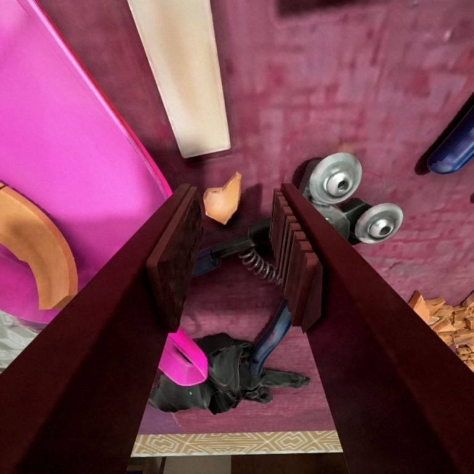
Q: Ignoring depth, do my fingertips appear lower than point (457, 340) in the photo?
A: no
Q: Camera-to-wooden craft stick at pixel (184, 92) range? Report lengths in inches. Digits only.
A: 3.1
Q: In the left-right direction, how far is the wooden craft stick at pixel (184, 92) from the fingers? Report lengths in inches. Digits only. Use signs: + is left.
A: 0.8
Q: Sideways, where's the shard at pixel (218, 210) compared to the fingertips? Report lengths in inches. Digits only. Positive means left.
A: 0.4
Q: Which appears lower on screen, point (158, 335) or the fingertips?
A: point (158, 335)
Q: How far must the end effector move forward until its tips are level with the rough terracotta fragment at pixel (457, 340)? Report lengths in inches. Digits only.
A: 1.0
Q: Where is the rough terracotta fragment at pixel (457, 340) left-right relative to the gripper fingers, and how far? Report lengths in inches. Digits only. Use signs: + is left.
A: -7.1
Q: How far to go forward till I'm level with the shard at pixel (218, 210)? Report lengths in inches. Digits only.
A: 1.0
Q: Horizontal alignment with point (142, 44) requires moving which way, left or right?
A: left
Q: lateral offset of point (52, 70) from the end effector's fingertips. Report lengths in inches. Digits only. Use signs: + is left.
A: 2.8
